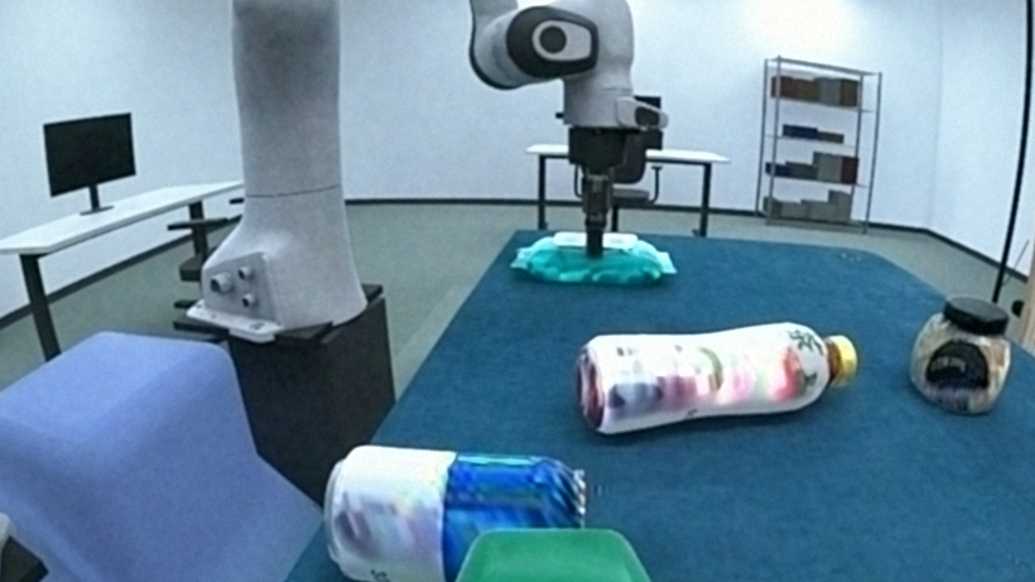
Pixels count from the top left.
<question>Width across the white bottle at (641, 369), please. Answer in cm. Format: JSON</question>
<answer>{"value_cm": 5.7}</answer>
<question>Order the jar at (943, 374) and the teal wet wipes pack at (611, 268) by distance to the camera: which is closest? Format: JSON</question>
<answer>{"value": "jar"}</answer>
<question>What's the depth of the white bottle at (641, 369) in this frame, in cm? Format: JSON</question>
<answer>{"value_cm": 34.2}</answer>
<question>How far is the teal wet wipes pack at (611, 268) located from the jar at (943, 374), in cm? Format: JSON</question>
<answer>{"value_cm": 40.7}</answer>
